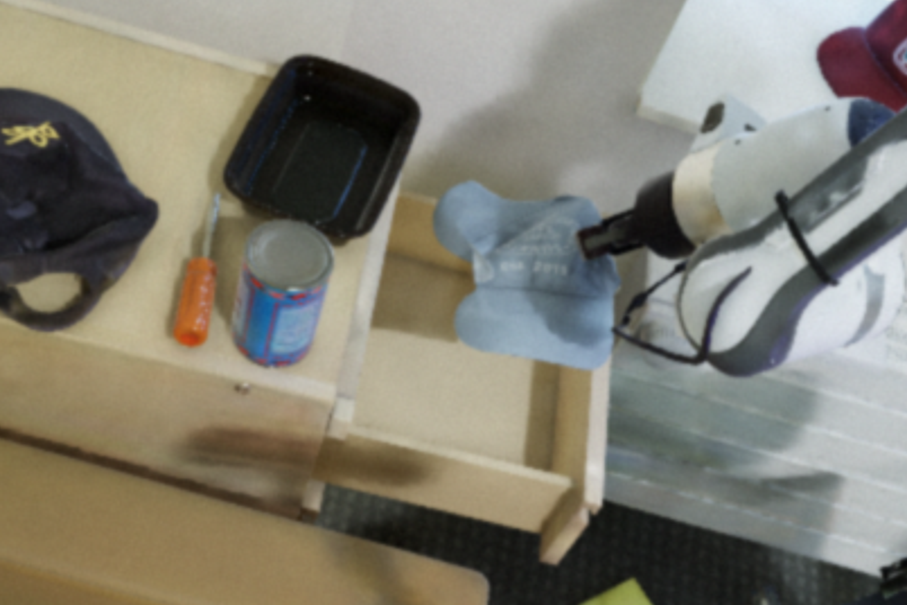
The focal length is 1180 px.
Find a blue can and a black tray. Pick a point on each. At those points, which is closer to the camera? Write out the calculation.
Blue can: pixel (276, 303), depth: about 97.1 cm
Black tray: pixel (316, 177), depth: about 117.8 cm
Depths: 97.1 < 117.8
Answer: blue can
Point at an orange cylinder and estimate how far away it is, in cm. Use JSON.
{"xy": [197, 290], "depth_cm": 103.4}
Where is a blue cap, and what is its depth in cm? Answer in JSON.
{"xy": [538, 308], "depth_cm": 106.4}
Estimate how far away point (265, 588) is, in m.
0.97
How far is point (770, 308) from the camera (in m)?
0.79
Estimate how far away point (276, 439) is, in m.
1.11
